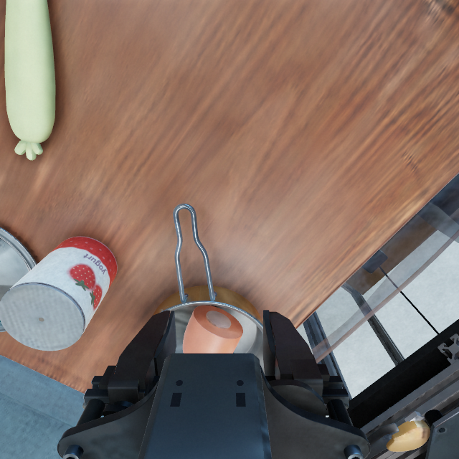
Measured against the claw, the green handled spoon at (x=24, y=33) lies left.
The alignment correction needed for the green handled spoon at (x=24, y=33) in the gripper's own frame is 9.5 cm to the left and 14.4 cm up.
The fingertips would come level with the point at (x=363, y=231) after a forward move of 6.6 cm.
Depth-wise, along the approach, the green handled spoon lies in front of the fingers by 3.7 cm.
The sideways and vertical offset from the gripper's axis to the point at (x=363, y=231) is 9.8 cm to the right and 3.1 cm up.
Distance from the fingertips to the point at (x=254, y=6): 17.0 cm.
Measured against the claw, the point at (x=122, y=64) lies left.
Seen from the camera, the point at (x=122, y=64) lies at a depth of 17.5 cm.
